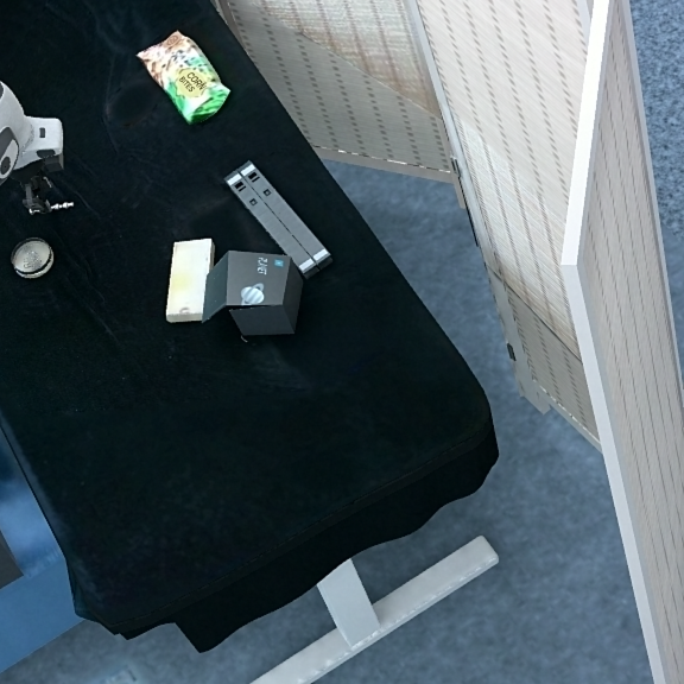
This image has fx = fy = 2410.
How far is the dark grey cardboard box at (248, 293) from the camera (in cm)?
413.5
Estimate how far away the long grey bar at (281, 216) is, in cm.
420.0
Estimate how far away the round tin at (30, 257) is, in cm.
435.0
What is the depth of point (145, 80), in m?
4.466
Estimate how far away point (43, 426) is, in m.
4.131
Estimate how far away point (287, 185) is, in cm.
426.7
